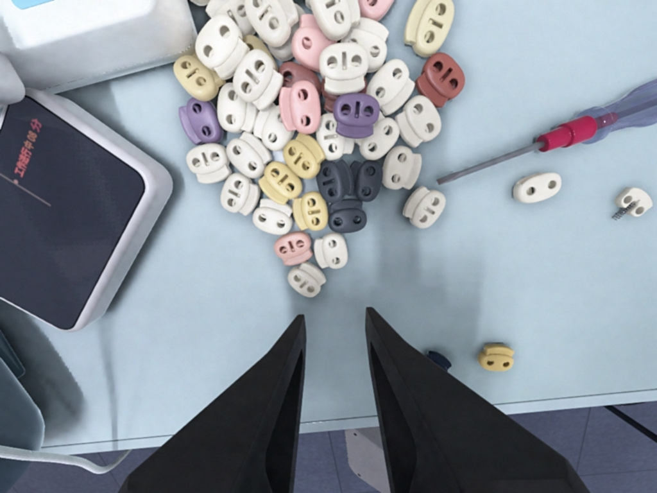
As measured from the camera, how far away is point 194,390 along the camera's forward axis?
0.539 feet

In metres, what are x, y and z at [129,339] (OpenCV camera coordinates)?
(-0.124, 0.058, 0.153)

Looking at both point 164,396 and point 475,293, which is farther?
point 164,396

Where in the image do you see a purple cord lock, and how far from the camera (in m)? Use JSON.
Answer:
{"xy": [207, 117], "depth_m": 0.108}

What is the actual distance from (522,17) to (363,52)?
7.0 centimetres

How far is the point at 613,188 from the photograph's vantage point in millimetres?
120

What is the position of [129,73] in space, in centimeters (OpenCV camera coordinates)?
(-8.7, -7.6, 10.7)

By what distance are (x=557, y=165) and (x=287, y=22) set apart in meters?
0.14

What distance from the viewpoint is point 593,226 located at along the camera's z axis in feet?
0.41

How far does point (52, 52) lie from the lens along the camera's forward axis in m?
0.09

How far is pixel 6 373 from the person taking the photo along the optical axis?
13.8 cm

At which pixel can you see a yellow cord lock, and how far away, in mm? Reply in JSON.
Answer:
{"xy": [314, 159], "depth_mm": 109}

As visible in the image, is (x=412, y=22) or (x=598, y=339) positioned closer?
(x=412, y=22)

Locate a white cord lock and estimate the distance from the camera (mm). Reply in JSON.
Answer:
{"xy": [241, 194], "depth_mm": 118}

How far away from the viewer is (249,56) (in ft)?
0.31

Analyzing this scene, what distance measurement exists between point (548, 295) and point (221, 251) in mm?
185

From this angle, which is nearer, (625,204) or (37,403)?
(625,204)

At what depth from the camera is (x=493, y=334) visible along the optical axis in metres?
0.15

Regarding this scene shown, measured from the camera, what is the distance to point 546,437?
4.042ft

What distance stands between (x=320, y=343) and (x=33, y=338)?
0.596 ft
